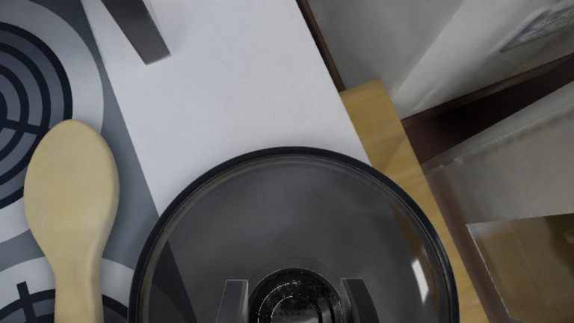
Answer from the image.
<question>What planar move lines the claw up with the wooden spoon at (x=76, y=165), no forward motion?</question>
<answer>left: 89 millimetres / up: 27 millimetres</answer>
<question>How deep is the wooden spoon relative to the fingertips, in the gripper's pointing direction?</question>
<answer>53 millimetres</answer>
